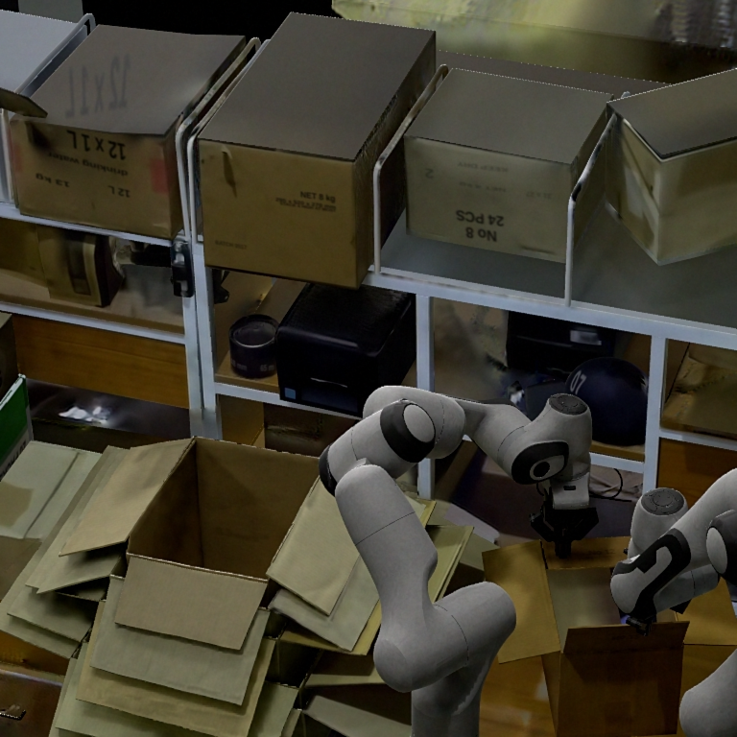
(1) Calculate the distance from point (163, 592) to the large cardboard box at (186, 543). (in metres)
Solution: 0.35 m
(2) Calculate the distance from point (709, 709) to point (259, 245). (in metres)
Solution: 1.28 m
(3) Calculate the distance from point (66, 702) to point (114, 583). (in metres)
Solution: 0.22 m
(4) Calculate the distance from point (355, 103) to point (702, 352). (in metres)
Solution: 0.80 m
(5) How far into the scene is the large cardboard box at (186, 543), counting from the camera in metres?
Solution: 4.55 m
